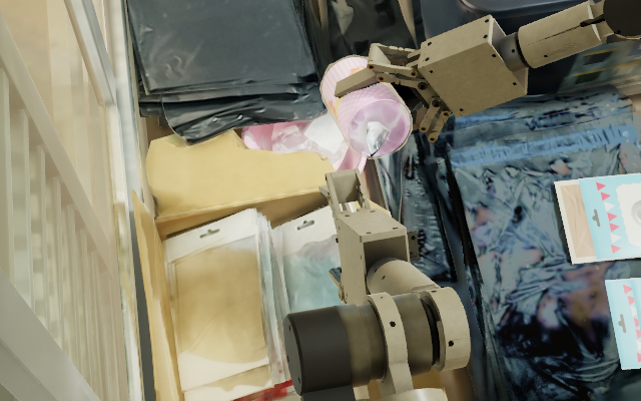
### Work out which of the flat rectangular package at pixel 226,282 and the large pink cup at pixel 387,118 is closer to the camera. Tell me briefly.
I'd say the large pink cup.

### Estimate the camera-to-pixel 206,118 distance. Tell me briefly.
I'd say 4.6 ft.

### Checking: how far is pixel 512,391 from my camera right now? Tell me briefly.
4.5 ft.

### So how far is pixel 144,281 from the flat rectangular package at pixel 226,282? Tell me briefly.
approx 0.5 ft

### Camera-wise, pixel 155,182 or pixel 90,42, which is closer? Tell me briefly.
It's pixel 90,42.

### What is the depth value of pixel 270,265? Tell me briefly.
4.4 ft or so.

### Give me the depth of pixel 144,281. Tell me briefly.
That's 3.9 ft.

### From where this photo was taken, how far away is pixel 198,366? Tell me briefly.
Maybe 4.3 ft.

